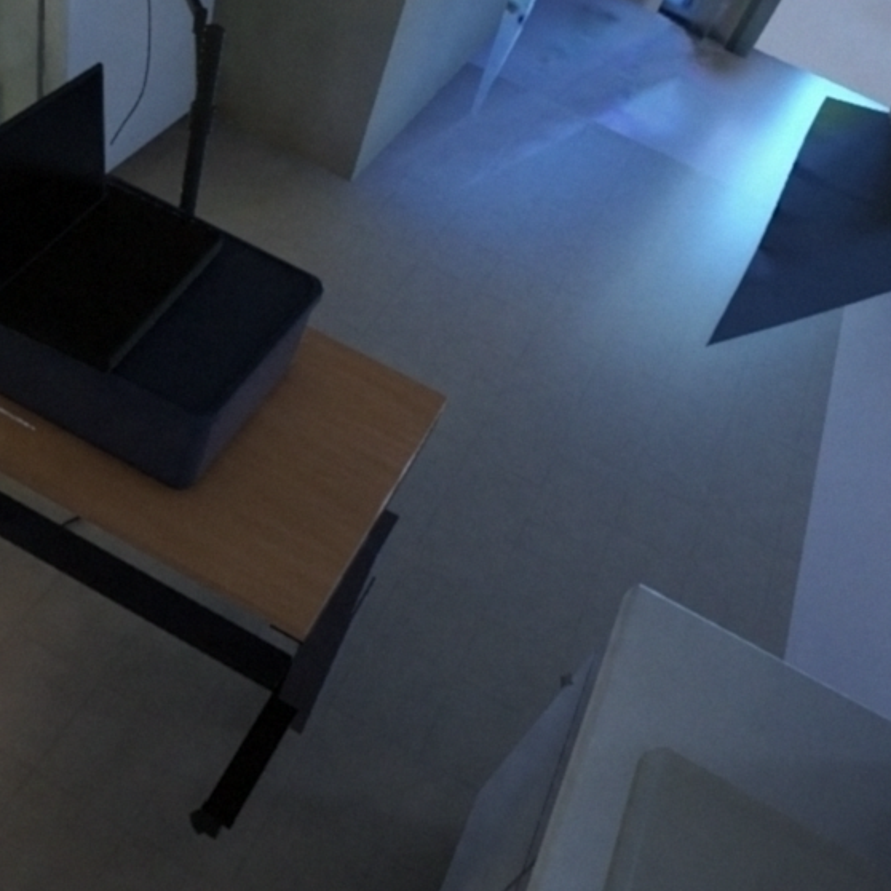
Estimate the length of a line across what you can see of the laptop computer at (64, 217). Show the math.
True size ≈ 37.2 cm
Edge pixels: (0, 124), (144, 333)
Size in the image = √((144 − 0)² + (333 − 124)²) = 254 px
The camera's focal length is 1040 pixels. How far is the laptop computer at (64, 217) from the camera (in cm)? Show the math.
Depth = focal length × true size ÷ size in the image = 1040 × 37.2 ÷ 254 = 152.3 cm
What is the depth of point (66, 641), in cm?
232.0
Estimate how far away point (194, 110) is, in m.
1.837
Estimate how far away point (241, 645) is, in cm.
227.7
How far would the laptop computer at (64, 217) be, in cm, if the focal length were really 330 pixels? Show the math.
Depth = focal length × true size ÷ size in the image = 330 × 37.2 ÷ 254 = 48.3 cm
